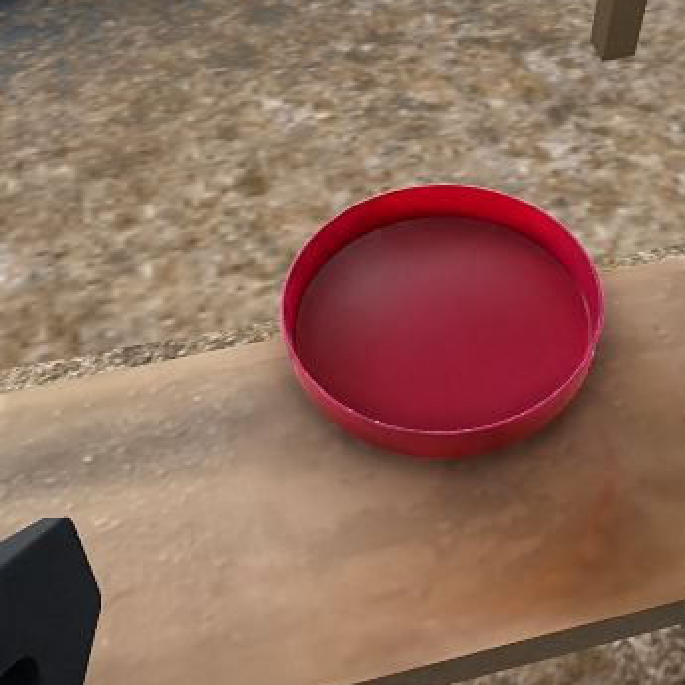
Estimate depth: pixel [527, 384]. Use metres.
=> 0.276 metres
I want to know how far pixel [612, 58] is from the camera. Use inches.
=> 60.3 inches
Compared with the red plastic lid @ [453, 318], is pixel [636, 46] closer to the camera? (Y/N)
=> N
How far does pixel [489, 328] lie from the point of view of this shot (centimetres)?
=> 29.4 centimetres
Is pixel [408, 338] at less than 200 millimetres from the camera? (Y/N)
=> N
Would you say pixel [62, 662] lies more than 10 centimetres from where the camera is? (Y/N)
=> N
